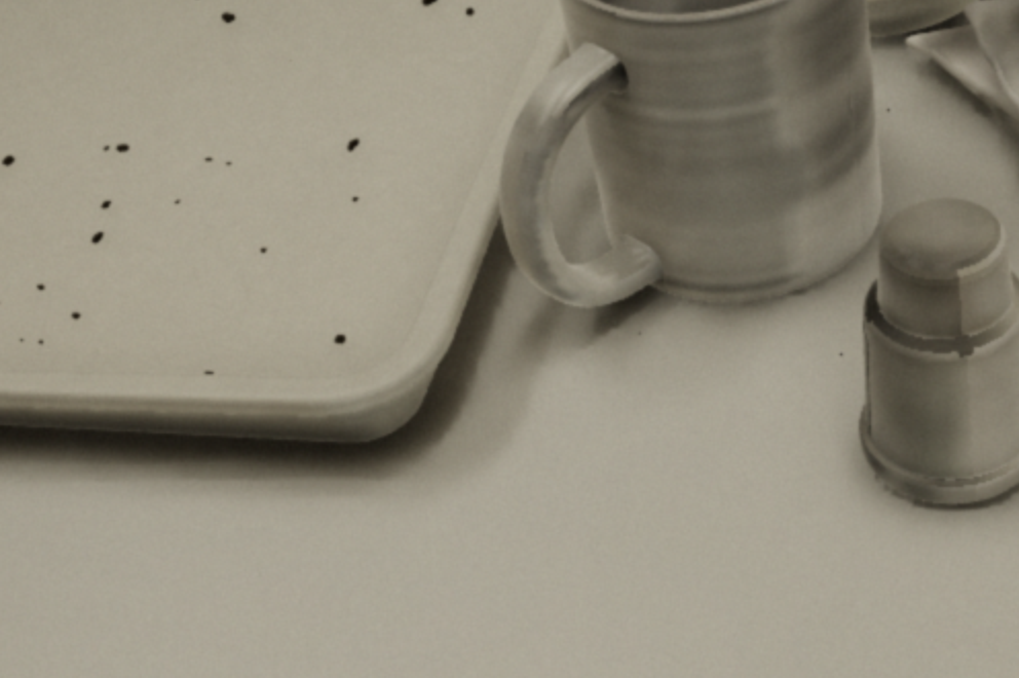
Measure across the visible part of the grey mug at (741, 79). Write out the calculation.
True span ≈ 9.2 cm
Endpoints: (538, 85), (873, 76)
Span in pixels = √((873 - 538)² + (85 - 76)²) = 335 px
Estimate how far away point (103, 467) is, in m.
0.49
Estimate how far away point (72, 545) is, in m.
0.47
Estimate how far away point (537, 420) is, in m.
0.48
